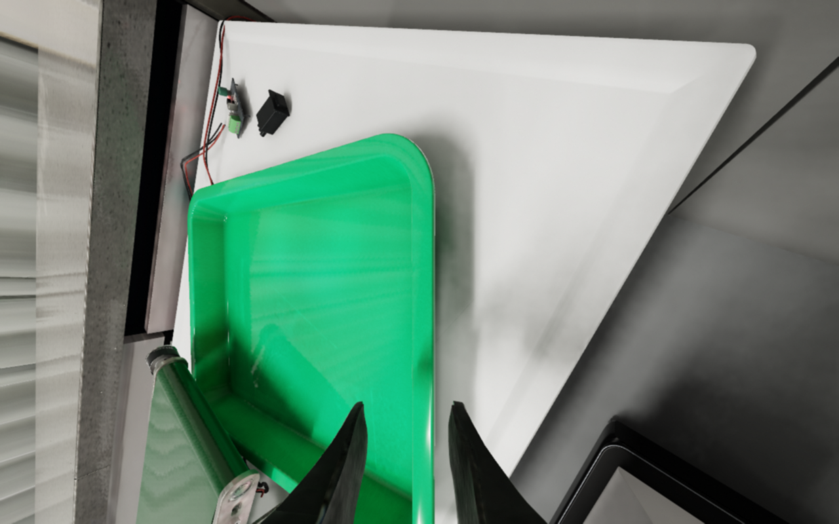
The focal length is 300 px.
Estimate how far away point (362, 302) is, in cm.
21.9
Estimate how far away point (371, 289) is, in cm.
21.4
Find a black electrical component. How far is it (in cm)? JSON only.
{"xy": [271, 114], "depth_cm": 26.4}
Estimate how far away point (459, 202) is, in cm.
17.6
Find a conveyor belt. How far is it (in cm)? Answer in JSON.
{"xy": [234, 504], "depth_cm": 22.2}
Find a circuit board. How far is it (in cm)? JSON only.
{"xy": [235, 111], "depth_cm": 31.4}
